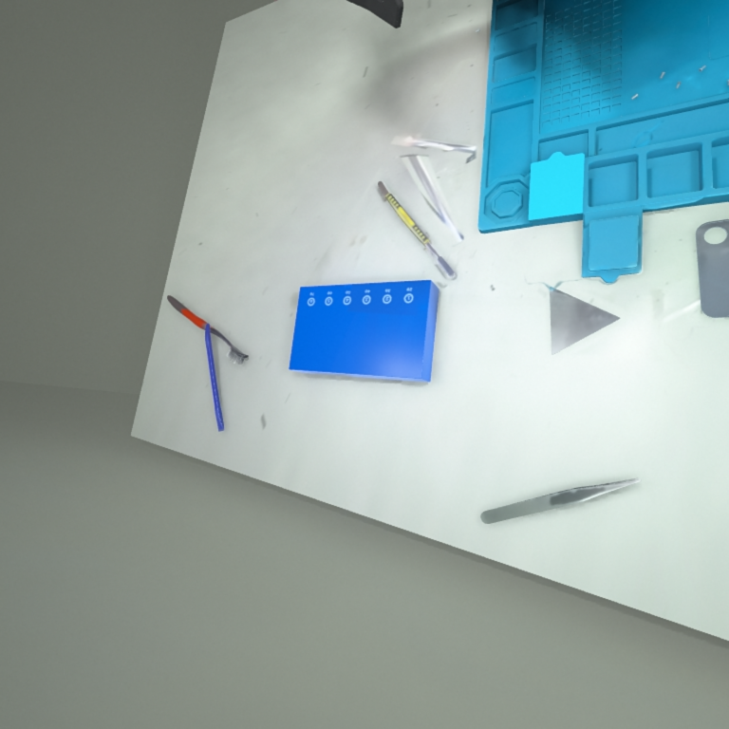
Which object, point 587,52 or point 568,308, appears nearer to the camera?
point 568,308

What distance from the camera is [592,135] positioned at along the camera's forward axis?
346 mm

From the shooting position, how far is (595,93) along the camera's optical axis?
0.356m

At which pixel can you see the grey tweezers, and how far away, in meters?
(494, 514), 0.337 meters

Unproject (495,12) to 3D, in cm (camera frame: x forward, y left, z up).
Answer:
(40.8, -13.2, 35.7)

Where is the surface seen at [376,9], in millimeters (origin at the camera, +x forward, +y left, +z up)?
(248, -7, 219)

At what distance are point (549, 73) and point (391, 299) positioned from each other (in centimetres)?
25.7

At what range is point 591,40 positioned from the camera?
364 millimetres

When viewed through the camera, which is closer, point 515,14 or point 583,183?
point 583,183

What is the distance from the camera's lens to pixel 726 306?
29.1 cm

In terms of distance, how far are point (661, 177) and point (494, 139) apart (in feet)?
0.489

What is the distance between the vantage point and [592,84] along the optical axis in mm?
358

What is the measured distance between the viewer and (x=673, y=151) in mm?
317

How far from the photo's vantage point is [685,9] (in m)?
0.333

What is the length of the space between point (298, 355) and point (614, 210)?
1.026ft

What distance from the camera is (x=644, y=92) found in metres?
0.337

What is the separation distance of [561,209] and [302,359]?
0.910 ft

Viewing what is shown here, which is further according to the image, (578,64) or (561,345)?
(578,64)
